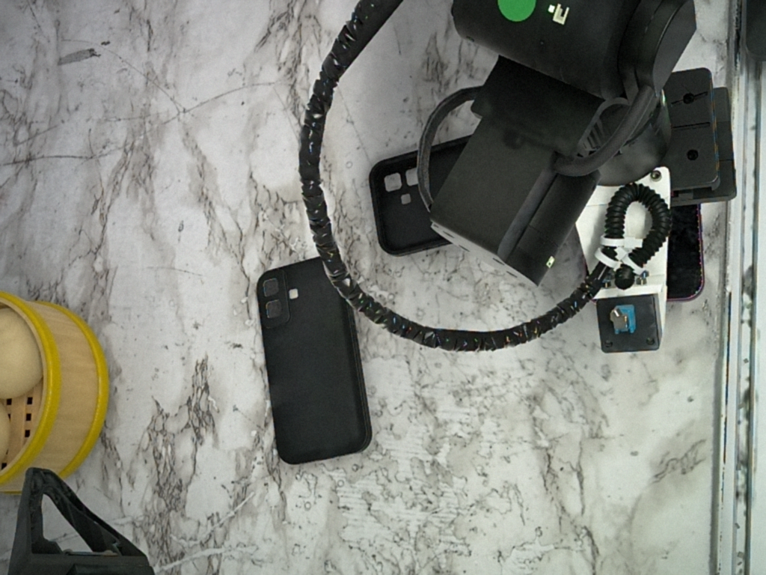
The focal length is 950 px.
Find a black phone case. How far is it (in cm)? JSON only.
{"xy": [308, 370], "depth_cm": 70.6}
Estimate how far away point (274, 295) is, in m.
0.725
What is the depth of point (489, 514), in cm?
64.7
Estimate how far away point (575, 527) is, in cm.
62.5
